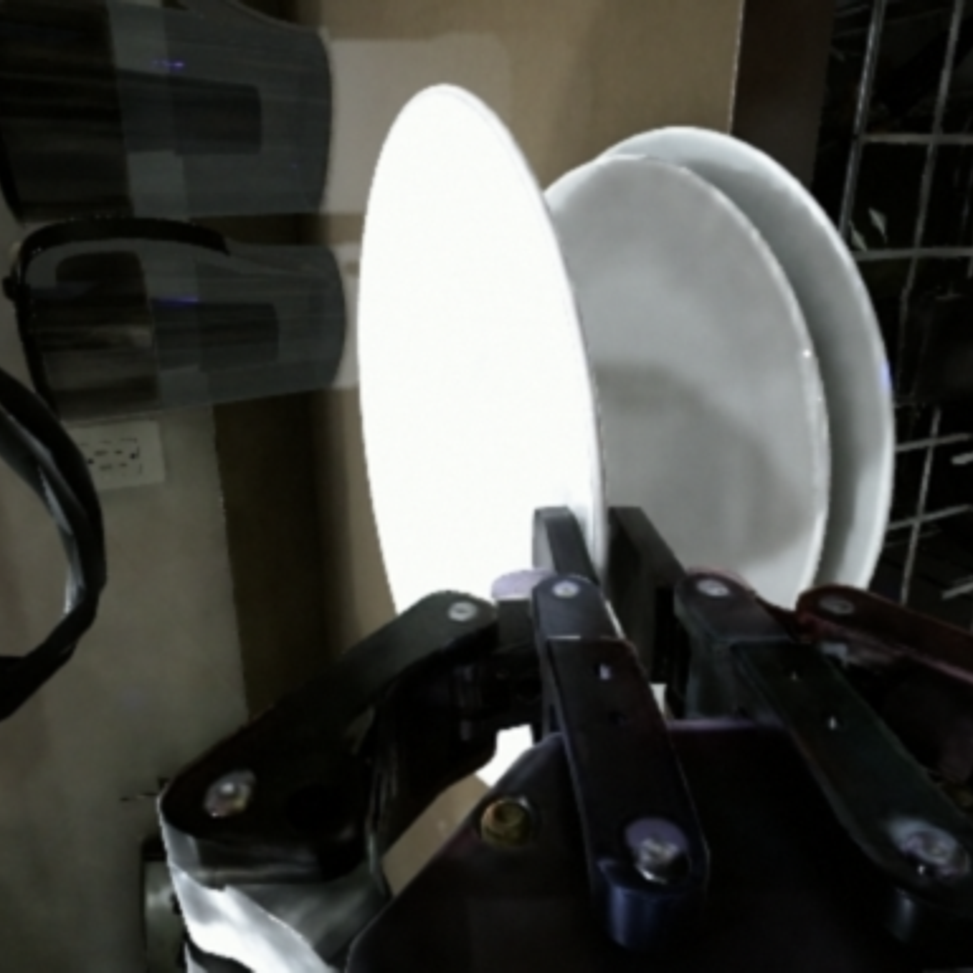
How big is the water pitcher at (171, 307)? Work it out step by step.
Actual size ~ 25.5 cm
Opposite edges: (18, 329), (341, 283)
Size in pixels = sqrt((341 - 18)**2 + (329 - 283)**2) = 326 px
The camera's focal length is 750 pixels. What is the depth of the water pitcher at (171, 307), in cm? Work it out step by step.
Depth = focal length * actual size / size in pixels = 750 * 25.5 / 326 = 58.7 cm
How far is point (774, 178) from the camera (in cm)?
20.7
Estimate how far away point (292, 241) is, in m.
0.798
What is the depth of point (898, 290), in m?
0.884
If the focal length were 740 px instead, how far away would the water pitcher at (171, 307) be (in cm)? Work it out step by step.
Depth = focal length * actual size / size in pixels = 740 * 25.5 / 326 = 57.9 cm
